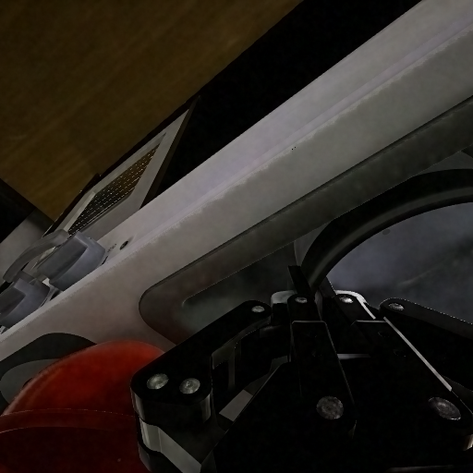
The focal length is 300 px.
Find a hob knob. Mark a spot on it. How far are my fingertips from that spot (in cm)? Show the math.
Where the fingertips would meet: at (302, 281), depth ≈ 16.8 cm
Hob knob: at (74, 250), depth ≈ 20.1 cm
Ahead = object depth - fingertip depth = 20.1 - 16.8 = 3.3 cm
Right of the fingertips ≈ -14.4 cm
Down from the fingertips ≈ -1.6 cm
Straight-line distance = sqrt(ahead^2 + right^2 + down^2) = sqrt(3.3^2 + (-14.4)^2 + (-1.6)^2) = 14.9 cm
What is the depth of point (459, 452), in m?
0.062
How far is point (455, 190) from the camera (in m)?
0.113
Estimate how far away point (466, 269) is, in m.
0.195
